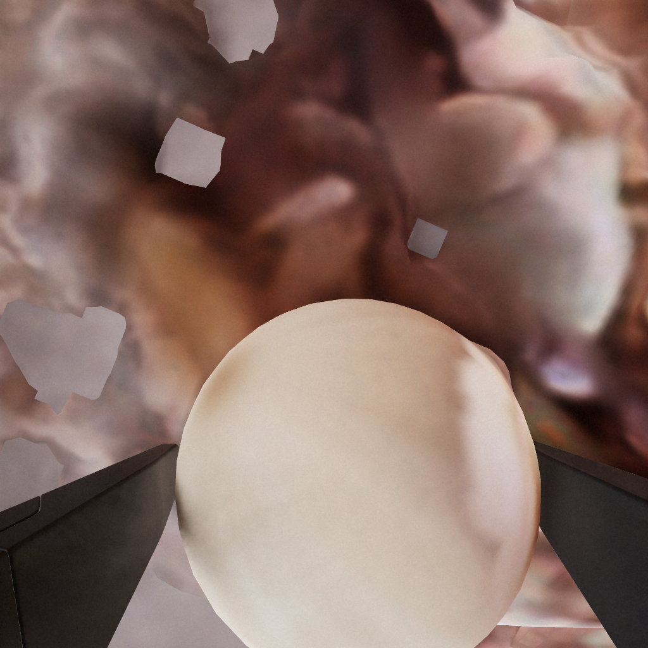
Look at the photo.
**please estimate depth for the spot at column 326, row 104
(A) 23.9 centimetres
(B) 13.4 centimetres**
(B)

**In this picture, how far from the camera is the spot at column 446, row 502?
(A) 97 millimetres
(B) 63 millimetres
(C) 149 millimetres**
(B)

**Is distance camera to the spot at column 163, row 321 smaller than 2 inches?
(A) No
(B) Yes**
(A)

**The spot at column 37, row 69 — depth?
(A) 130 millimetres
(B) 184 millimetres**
(A)

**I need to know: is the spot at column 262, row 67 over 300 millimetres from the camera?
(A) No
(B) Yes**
(A)

